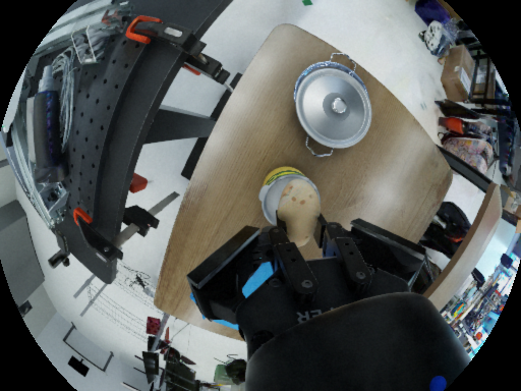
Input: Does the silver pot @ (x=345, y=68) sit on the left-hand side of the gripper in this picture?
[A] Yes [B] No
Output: [B]
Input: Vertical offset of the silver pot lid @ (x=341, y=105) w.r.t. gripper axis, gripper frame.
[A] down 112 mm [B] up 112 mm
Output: [B]
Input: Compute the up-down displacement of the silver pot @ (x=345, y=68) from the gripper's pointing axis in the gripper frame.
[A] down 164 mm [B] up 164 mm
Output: [B]
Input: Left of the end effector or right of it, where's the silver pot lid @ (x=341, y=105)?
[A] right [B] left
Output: [A]
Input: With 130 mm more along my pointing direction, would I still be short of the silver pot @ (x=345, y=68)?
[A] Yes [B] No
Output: [B]
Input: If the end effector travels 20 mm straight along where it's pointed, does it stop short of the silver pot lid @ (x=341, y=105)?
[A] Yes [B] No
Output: [A]
